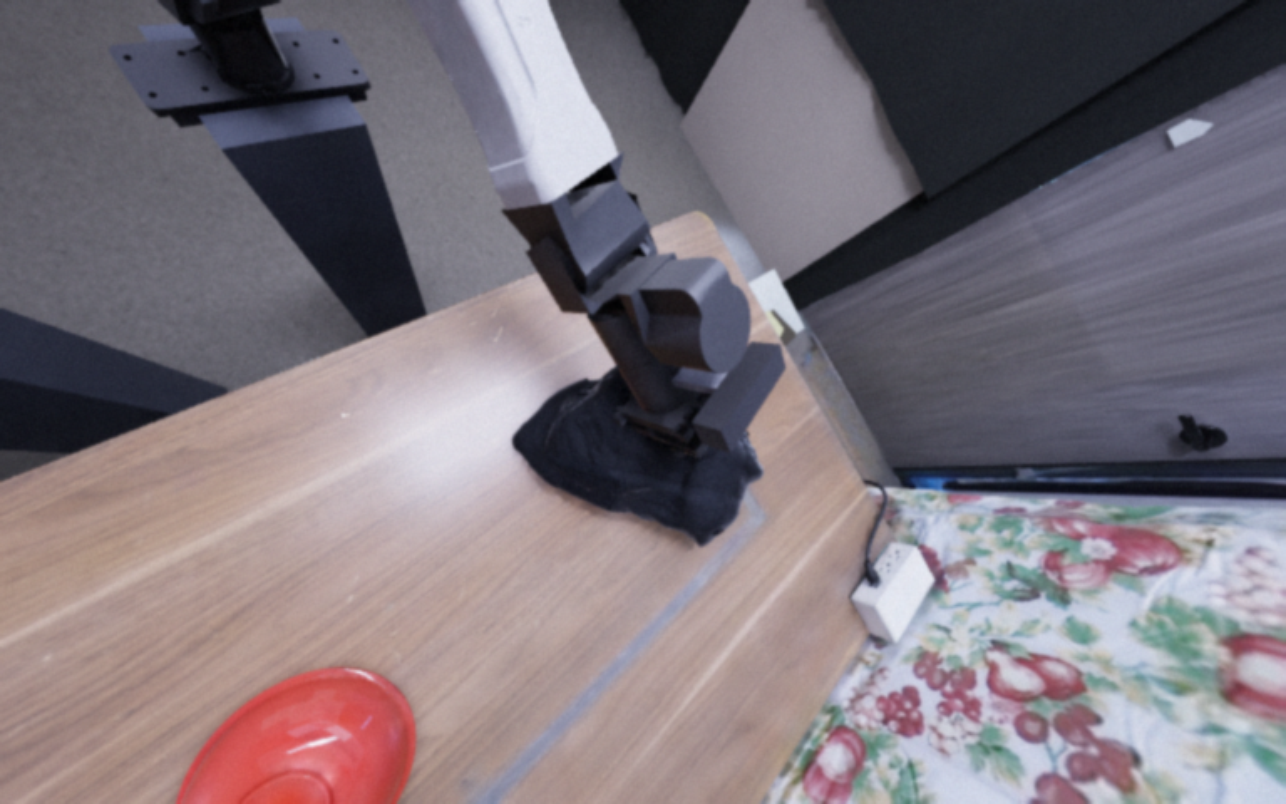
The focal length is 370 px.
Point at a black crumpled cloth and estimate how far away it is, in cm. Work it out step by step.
Pixel: (700, 496)
Opposite edges: (541, 405), (741, 503)
Size in pixels = sqrt((741 - 541)^2 + (503 - 405)^2) = 223 px
Real size ≈ 25.5 cm
Distance from the camera = focal length * real size / size in pixels = 370 * 25.5 / 223 = 42.3 cm
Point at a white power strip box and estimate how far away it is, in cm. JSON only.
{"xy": [891, 598], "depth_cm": 57.3}
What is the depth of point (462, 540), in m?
0.40
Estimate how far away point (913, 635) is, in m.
0.58
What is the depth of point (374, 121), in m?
1.28
